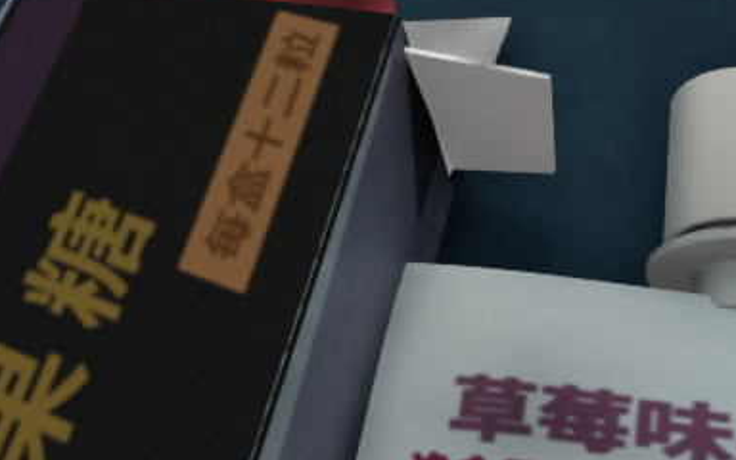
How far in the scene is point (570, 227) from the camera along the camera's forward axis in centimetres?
15.9

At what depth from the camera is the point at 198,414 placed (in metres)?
0.11

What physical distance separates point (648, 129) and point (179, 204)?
6.9cm

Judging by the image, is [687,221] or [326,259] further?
[687,221]

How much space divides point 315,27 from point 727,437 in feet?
0.20

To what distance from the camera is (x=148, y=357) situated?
0.12m

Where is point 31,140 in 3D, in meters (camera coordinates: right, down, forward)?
(-0.037, -0.010, 0.132)

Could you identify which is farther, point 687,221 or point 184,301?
point 687,221

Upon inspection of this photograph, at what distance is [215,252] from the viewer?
0.12 meters

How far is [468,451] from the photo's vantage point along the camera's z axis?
130 mm

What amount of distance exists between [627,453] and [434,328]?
26 mm

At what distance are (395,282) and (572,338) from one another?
0.02 m

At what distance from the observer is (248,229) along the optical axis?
0.397 ft

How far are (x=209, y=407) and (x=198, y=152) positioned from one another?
2.8 cm

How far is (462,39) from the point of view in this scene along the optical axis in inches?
6.59

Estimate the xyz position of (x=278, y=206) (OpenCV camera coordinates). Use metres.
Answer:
(-0.009, -0.002, 0.122)

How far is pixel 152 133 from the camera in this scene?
0.423ft

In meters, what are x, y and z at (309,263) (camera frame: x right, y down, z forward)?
(-0.006, 0.003, 0.118)

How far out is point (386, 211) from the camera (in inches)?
5.36

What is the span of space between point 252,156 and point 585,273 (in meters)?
0.05
